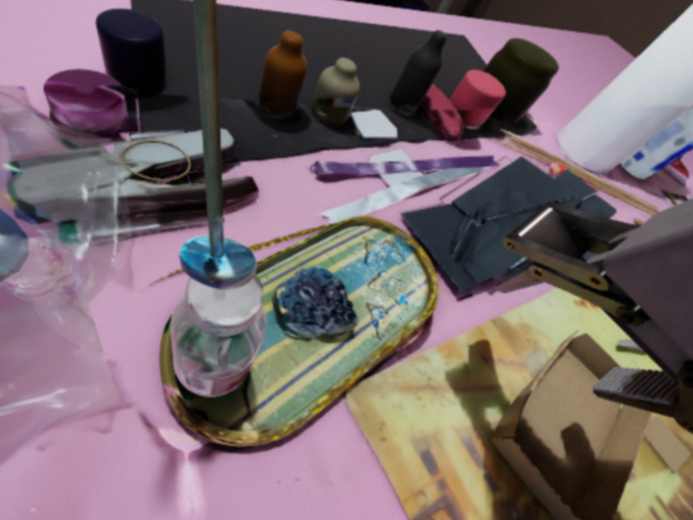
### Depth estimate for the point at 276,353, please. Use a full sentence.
The point at 276,353 has a depth from the camera of 0.239 meters.

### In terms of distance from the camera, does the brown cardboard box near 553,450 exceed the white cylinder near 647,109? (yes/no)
no

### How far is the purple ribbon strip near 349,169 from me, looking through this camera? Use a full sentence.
The distance from the camera to the purple ribbon strip near 349,169 is 0.378 meters.

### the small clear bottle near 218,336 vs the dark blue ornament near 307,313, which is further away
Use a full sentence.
Of the small clear bottle near 218,336 and the dark blue ornament near 307,313, the one farther from the camera is the dark blue ornament.

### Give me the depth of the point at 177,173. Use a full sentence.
The point at 177,173 lies at roughly 0.298 meters from the camera.

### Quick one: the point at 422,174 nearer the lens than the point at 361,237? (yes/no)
no

